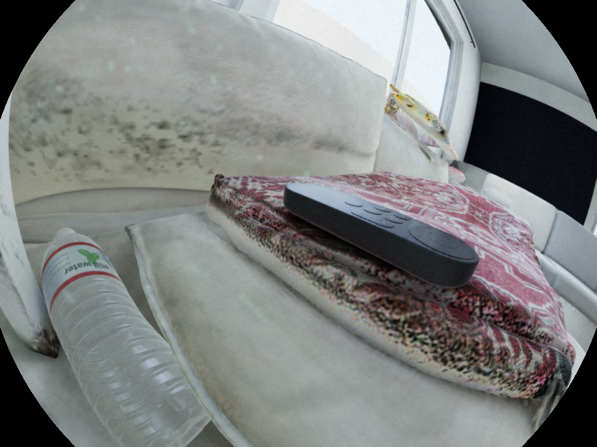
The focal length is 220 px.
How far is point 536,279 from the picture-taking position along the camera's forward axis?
87 mm

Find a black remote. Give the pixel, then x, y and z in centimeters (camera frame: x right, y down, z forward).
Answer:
[443, 261], at (5.1, 1.3, 6.4)

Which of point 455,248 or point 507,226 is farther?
point 507,226

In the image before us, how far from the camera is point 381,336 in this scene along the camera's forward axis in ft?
0.244

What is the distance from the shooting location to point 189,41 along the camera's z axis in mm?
153

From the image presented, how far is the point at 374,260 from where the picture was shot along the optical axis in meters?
0.093

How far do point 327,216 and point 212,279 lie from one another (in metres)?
0.065

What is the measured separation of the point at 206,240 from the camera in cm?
13.9

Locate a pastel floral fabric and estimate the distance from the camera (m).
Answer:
(401, 103), 0.628 m

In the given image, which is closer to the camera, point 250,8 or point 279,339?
point 279,339

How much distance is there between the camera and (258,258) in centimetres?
12.1

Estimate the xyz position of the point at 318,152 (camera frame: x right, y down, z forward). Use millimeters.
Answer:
(39, -138, 408)

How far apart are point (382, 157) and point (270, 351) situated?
2.178 feet

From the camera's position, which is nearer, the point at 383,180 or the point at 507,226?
the point at 507,226

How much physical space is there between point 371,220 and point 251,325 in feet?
0.214

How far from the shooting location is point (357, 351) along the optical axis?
72mm

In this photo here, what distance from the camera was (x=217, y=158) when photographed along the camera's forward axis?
329mm

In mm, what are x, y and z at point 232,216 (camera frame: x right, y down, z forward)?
(-46, -5, 147)

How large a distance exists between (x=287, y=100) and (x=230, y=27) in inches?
5.35
